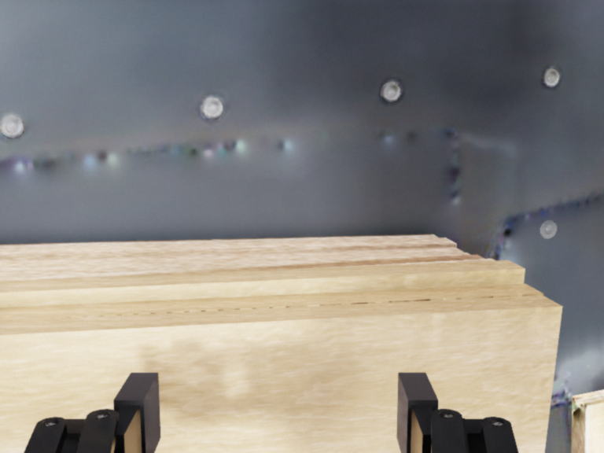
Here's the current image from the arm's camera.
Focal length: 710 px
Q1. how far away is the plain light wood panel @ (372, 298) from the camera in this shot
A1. Around 242 millimetres.

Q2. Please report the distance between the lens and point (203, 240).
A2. 318 millimetres, roughly.

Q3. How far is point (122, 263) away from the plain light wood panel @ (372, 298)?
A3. Approximately 102 millimetres.

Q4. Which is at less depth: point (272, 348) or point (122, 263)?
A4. It's point (272, 348).

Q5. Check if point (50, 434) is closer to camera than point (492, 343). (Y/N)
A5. Y

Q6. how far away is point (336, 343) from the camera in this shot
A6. 225 millimetres from the camera.

